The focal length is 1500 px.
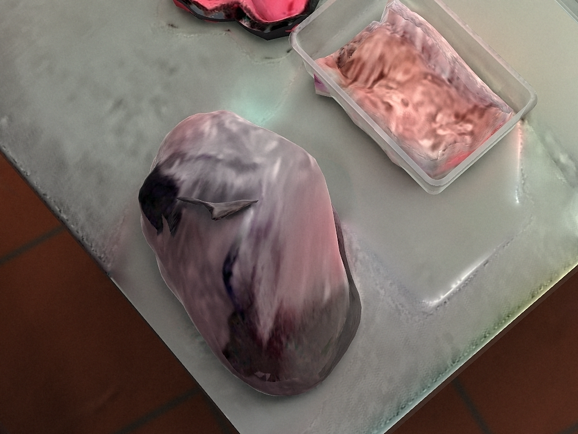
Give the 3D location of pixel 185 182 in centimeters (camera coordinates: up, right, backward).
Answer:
(2.8, -8.4, -122.3)

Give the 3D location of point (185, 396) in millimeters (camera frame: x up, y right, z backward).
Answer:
(-243, -140, -2033)

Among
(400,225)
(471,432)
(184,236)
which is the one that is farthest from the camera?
(471,432)

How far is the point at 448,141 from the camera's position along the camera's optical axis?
4.181ft

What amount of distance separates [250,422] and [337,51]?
0.34m

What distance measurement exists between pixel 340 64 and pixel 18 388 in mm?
899

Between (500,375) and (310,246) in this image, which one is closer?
(310,246)

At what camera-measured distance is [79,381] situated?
2.05 metres

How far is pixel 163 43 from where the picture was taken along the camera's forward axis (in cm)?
136.2

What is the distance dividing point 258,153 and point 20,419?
37.06 inches

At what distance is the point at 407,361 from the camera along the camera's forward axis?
1.26 meters

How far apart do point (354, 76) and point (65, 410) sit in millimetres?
883

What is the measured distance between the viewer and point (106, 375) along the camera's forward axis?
80.59 inches

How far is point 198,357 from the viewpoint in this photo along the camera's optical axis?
1.27 m

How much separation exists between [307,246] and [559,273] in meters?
0.23

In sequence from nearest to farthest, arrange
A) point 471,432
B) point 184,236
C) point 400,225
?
point 184,236 < point 400,225 < point 471,432

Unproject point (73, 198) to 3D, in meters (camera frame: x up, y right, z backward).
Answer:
(0.017, -0.190, -1.320)

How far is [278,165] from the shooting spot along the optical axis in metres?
1.21

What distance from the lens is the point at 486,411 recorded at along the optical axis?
6.587 feet

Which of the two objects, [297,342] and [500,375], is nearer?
[297,342]

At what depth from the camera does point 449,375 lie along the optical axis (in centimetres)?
125.5

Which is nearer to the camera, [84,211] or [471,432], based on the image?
[84,211]

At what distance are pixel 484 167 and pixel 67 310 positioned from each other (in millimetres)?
920
